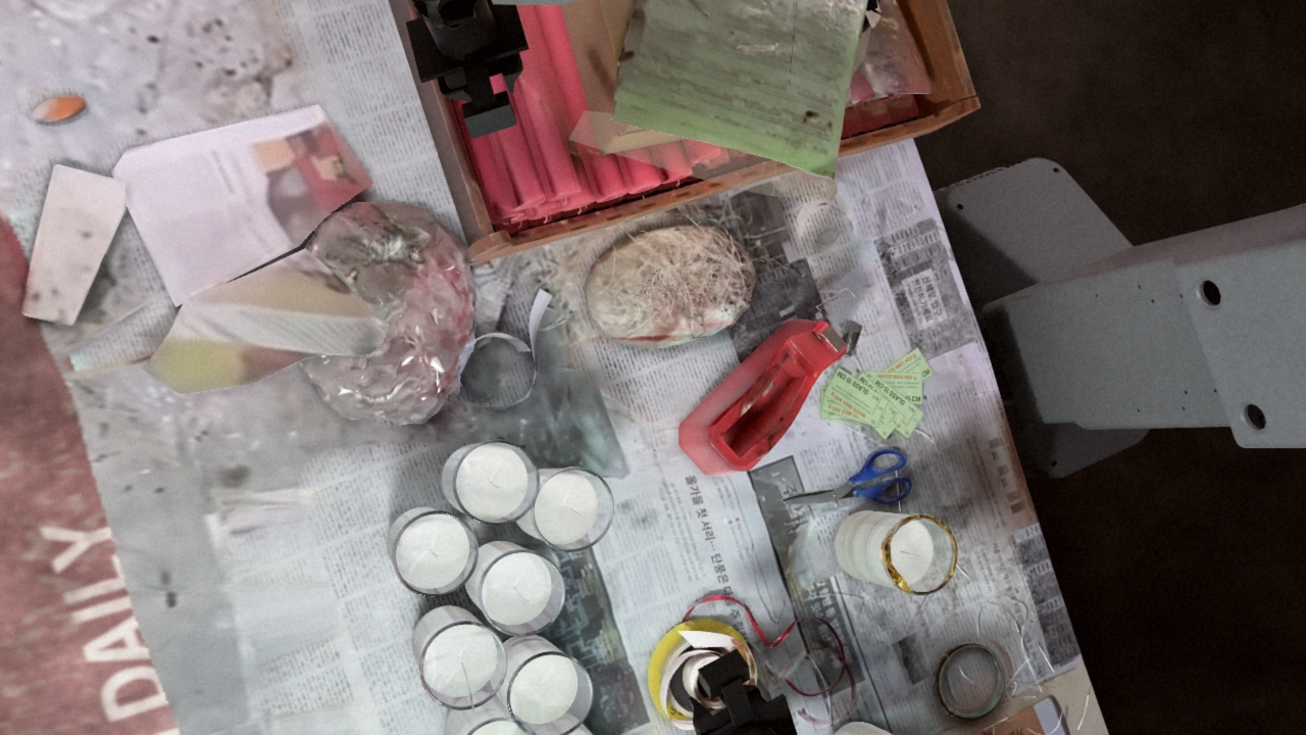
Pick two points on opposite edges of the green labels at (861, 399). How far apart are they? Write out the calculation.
Physical size ≈ 7.4 cm
Endpoints: (826, 387), (885, 407)
Size in pixels = √((885 − 826)² + (407 − 387)²) = 62 px
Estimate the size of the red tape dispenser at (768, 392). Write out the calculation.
Physical size ≈ 20.5 cm
Endpoints: (696, 465), (833, 328)
Size in pixels = √((833 − 696)² + (465 − 328)²) = 194 px
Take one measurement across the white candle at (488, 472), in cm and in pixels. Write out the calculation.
Physical size ≈ 8.0 cm
Endpoints: (481, 442), (501, 525)
Size in pixels = √((501 − 481)² + (525 − 442)²) = 85 px
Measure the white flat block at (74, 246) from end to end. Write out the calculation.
Physical size ≈ 15.0 cm
Endpoints: (56, 322), (93, 173)
Size in pixels = √((93 − 56)² + (322 − 173)²) = 154 px
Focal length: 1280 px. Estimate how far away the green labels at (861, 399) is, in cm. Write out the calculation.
Distance = focal length × physical size ÷ size in pixels = 1280 × 7.4 ÷ 62 = 152.8 cm
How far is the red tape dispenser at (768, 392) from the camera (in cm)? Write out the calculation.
Distance = focal length × physical size ÷ size in pixels = 1280 × 20.5 ÷ 194 = 135.3 cm
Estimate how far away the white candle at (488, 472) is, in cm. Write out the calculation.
Distance = focal length × physical size ÷ size in pixels = 1280 × 8.0 ÷ 85 = 120.5 cm
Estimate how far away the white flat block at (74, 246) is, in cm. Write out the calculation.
Distance = focal length × physical size ÷ size in pixels = 1280 × 15.0 ÷ 154 = 124.7 cm
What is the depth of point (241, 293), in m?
1.27
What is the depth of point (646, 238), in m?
1.39
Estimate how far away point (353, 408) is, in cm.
129.4
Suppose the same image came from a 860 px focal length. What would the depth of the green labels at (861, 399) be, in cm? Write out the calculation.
Distance = focal length × physical size ÷ size in pixels = 860 × 7.4 ÷ 62 = 102.6 cm
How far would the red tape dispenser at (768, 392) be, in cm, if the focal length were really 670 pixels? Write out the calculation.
Distance = focal length × physical size ÷ size in pixels = 670 × 20.5 ÷ 194 = 70.8 cm
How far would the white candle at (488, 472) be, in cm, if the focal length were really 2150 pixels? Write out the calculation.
Distance = focal length × physical size ÷ size in pixels = 2150 × 8.0 ÷ 85 = 202.4 cm
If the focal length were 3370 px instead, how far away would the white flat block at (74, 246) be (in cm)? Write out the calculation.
Distance = focal length × physical size ÷ size in pixels = 3370 × 15.0 ÷ 154 = 328.2 cm
